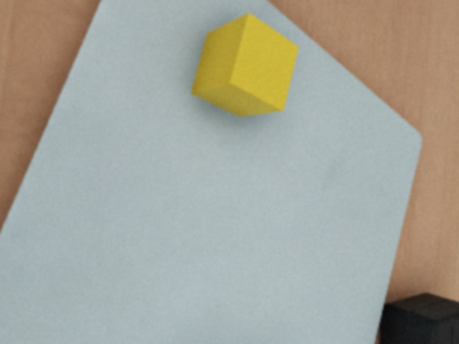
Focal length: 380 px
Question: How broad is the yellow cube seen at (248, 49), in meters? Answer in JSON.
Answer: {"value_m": 0.034}

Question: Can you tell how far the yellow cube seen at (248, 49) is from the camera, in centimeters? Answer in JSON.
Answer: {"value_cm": 12.1}

